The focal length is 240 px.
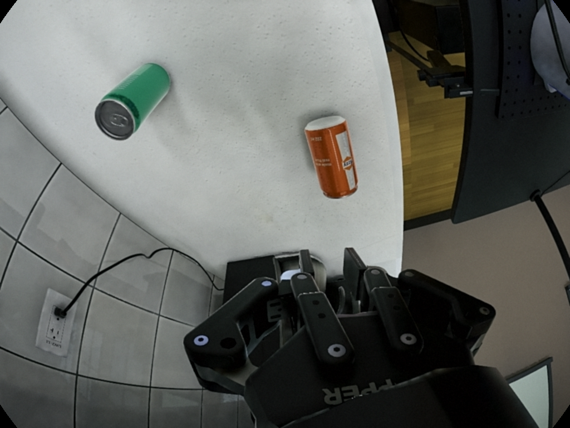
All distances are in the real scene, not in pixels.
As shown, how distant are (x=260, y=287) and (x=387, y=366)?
69mm

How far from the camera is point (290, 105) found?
0.977ft

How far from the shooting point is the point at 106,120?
19.0 centimetres

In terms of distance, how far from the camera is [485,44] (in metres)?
0.180

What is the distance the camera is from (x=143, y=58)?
0.222 m

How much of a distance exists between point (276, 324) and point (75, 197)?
538 millimetres

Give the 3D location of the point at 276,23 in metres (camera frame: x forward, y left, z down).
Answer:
(0.206, 0.009, -0.214)

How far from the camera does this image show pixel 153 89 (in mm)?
217

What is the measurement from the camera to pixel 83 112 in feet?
0.882

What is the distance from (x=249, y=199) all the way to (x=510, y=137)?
552 mm

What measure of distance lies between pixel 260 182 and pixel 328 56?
24.6cm

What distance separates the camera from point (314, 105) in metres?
0.296

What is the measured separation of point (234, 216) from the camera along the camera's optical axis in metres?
0.507

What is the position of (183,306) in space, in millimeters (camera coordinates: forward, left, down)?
(618, 300, 274)

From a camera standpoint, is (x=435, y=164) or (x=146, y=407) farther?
(x=435, y=164)

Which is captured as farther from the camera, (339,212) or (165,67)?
(339,212)

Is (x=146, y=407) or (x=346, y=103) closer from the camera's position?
(x=346, y=103)

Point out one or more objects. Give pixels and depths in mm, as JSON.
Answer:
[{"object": "wall outlet", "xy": [57, 340], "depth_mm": 251}, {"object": "orange can", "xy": [339, 156], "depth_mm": 287}, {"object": "green soda can", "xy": [134, 93], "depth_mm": 189}, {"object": "black power cord", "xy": [84, 286], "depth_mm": 314}]
